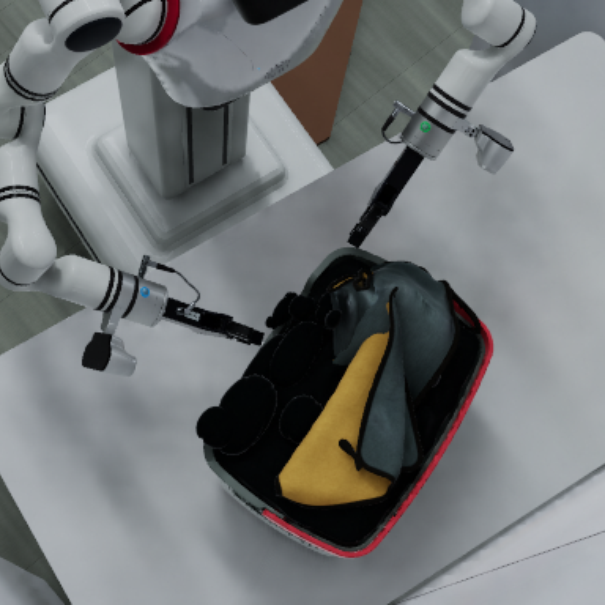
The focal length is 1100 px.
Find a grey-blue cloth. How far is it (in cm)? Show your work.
Pixel: (421, 341)
Edges: (327, 287), (451, 356)
Size in pixels = √((451 - 327)² + (356 - 287)²) = 142 px
Real size ≈ 18.5 cm
Depth = focal length × real size / size in pixels = 1100 × 18.5 / 142 = 143.3 cm
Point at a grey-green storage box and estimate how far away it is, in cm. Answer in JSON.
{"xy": [281, 520], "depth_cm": 138.8}
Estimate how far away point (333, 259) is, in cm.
150.1
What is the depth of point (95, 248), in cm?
221.1
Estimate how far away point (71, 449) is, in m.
1.607
